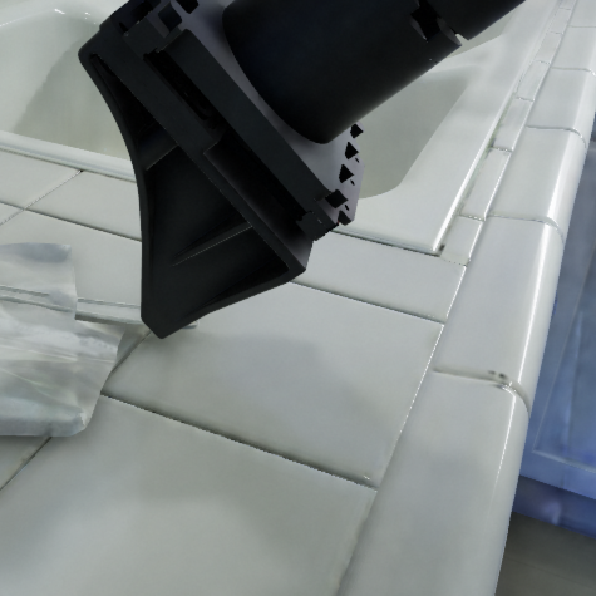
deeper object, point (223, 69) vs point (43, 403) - Point (43, 403).
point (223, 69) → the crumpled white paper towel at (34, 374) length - 0.138m.
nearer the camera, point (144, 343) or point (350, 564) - Point (350, 564).
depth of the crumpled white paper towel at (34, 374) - 0.317m.
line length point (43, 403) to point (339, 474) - 0.105m.
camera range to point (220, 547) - 0.272m.
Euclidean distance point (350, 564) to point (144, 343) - 0.130m.
